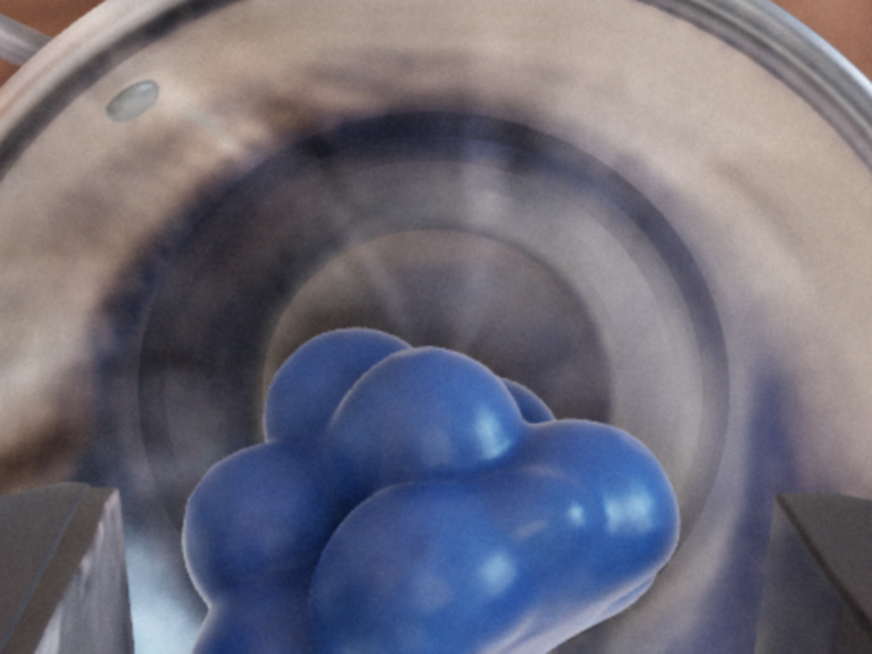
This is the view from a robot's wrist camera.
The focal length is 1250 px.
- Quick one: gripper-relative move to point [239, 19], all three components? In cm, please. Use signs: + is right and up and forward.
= (-1.6, 4.5, 1.0)
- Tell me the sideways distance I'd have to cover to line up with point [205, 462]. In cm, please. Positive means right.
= -2.5
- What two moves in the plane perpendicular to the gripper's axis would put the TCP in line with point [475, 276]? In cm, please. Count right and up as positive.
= (0.4, 1.5)
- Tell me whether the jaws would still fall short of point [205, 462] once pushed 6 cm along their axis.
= No
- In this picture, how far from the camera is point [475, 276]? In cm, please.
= 12.8
